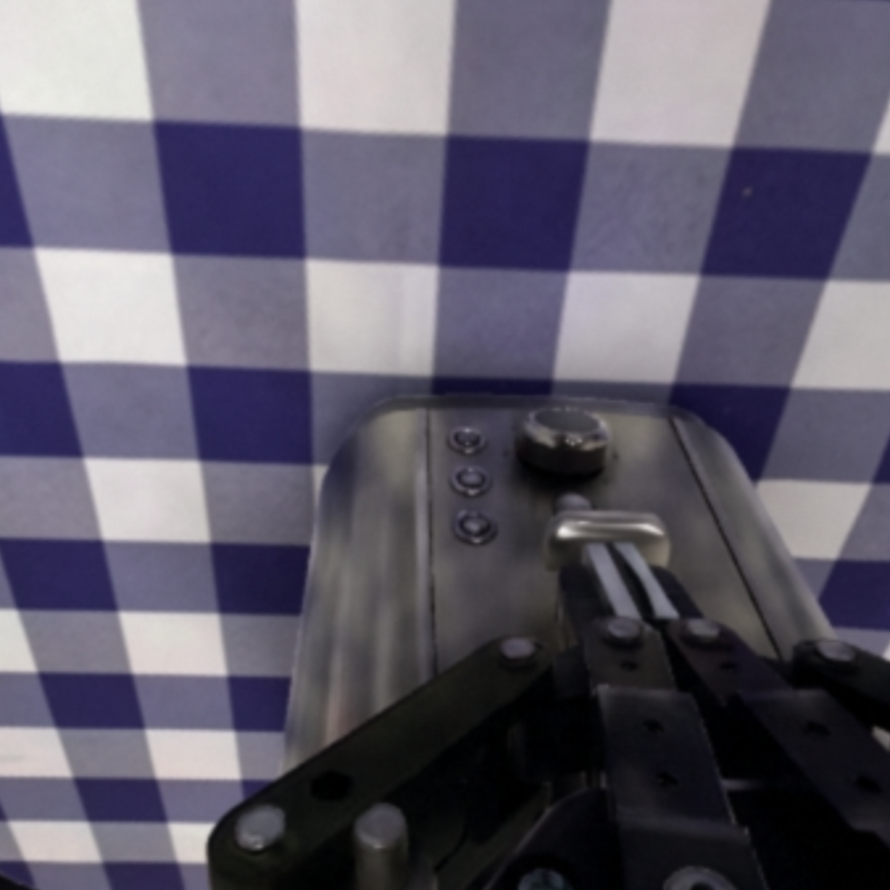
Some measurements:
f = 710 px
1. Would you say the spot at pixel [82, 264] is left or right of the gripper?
left
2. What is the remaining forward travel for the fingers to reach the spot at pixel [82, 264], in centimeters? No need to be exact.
8 centimeters
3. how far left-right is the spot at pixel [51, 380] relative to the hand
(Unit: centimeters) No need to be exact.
left by 18 centimeters
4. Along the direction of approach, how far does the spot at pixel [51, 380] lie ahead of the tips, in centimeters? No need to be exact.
9 centimeters
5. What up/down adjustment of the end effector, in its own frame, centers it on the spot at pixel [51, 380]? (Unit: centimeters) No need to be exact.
up by 3 centimeters
